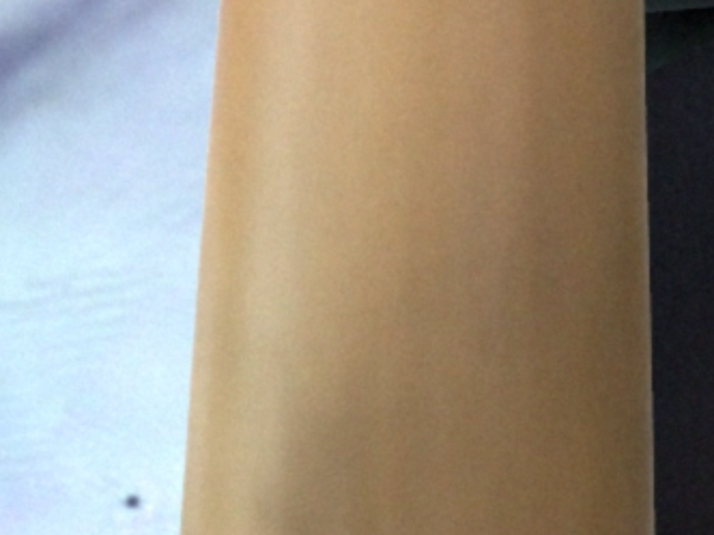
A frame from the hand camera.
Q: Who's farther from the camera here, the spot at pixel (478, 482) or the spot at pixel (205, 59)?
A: spot at pixel (205, 59)
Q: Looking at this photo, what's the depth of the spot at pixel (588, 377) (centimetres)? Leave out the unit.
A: 10.1
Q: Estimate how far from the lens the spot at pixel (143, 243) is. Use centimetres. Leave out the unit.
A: 28.6
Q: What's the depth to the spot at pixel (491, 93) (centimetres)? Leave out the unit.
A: 10.1
